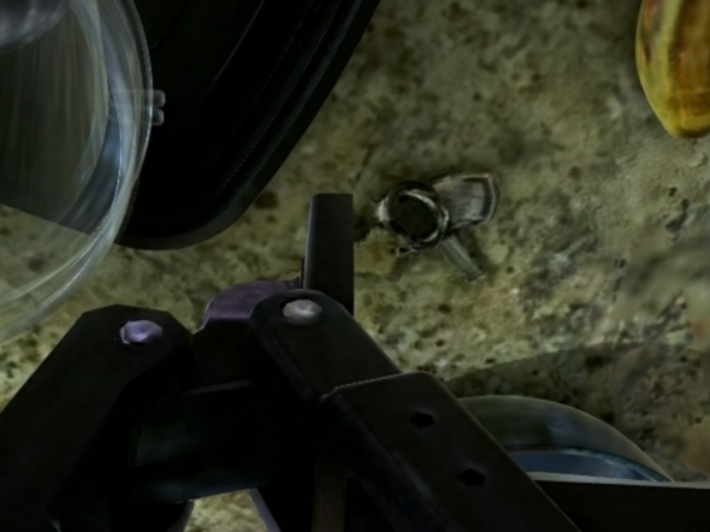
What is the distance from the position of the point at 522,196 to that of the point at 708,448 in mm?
185

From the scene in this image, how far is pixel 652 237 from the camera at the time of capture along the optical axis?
42.9 cm

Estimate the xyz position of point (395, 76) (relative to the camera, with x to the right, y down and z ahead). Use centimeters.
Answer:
(1.4, -6.8, 36.8)

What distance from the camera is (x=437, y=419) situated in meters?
0.097

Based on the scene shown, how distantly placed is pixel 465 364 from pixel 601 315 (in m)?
0.062

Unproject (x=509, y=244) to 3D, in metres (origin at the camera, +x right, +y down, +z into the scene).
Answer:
(0.062, -0.009, 0.418)

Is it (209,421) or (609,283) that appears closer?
(209,421)

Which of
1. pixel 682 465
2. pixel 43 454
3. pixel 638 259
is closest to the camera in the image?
pixel 43 454

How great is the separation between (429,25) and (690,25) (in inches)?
3.41

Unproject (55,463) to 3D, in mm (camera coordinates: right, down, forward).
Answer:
(-27, 18, 94)

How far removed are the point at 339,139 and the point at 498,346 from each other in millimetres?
126

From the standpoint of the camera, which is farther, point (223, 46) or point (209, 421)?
point (223, 46)

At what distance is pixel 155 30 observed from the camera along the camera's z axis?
33.8 cm

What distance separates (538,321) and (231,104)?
0.173 meters

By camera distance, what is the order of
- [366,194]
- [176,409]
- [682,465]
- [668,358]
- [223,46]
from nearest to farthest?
[176,409] < [223,46] < [366,194] < [668,358] < [682,465]

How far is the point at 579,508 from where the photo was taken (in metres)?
0.098

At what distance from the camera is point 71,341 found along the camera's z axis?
0.371ft

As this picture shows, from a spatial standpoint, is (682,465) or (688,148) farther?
(682,465)

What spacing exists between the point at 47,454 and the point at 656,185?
355 millimetres

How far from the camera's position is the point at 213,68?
35.2cm

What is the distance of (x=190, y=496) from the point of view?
12.3 cm

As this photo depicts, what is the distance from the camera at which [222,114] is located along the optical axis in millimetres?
347

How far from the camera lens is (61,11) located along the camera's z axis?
0.301 m
